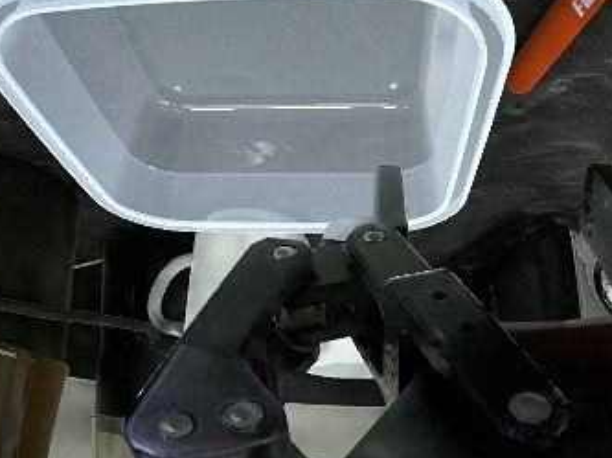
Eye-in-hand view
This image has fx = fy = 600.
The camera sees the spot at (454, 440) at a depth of 0.08 metres.
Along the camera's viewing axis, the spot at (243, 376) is 0.09 metres out.
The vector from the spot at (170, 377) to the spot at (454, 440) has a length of 0.04 metres.
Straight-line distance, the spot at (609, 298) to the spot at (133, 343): 0.32 metres.
